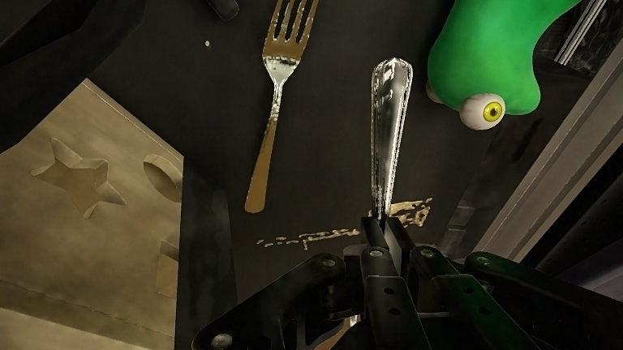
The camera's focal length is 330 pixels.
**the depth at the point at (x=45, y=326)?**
3.9 inches

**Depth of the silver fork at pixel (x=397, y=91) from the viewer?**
5.4 inches

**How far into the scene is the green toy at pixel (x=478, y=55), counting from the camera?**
7.4 inches

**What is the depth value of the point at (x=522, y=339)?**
3.0 inches

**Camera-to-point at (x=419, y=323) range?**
3.2 inches

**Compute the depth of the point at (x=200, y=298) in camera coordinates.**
6.3 inches

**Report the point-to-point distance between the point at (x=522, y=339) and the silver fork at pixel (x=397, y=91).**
3.8 inches

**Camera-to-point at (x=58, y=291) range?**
4.1 inches

